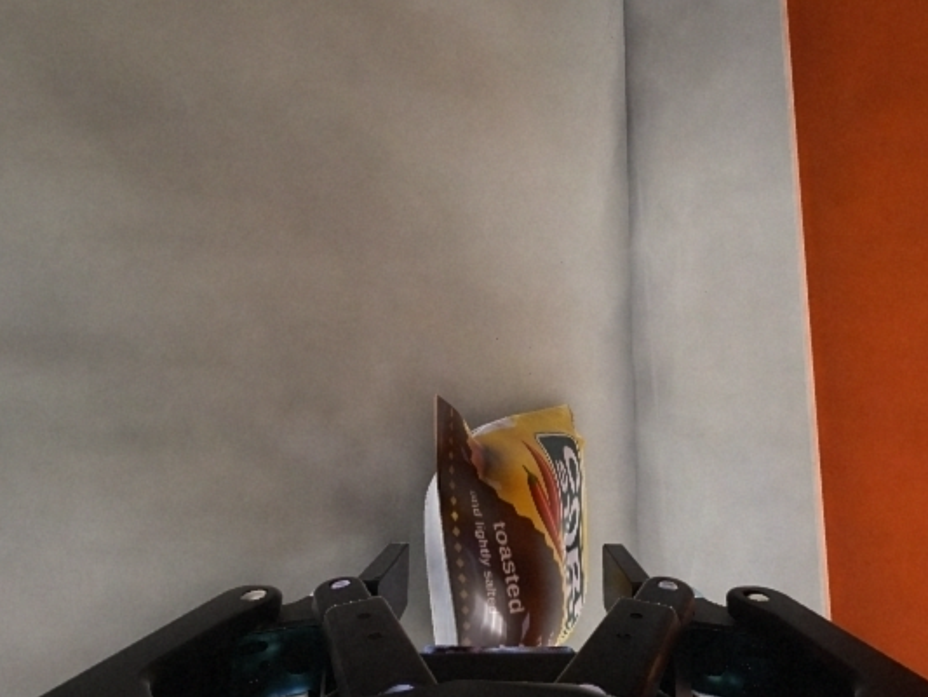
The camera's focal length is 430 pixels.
The axial distance from the jaws to point (x=907, y=133) is 4.2 cm.
Compared with the fingertips, point (x=646, y=413) sits off to the side by 9.5 cm right.
Relative to the camera, point (x=646, y=413) sits at a depth of 29.4 cm.
Lining my fingers up with point (x=907, y=133) takes a sideways move of 20.7 cm right.
